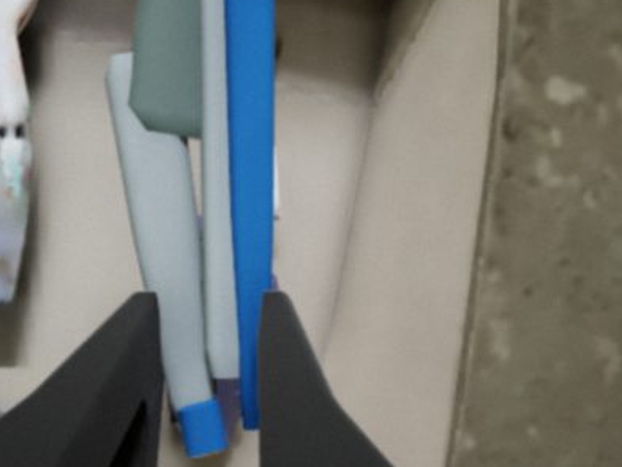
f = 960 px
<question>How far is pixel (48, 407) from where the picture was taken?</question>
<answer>From the lens, pixel (48, 407) is about 92 millimeters away.</answer>
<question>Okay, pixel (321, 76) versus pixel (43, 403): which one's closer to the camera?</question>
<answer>Of the two, pixel (321, 76) and pixel (43, 403), the one nearest the camera is pixel (43, 403).</answer>
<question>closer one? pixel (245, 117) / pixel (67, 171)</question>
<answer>Looking at pixel (245, 117) and pixel (67, 171), the camera sits closer to pixel (245, 117).</answer>
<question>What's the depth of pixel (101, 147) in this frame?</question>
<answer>The estimated depth of pixel (101, 147) from the camera is 202 millimeters.</answer>
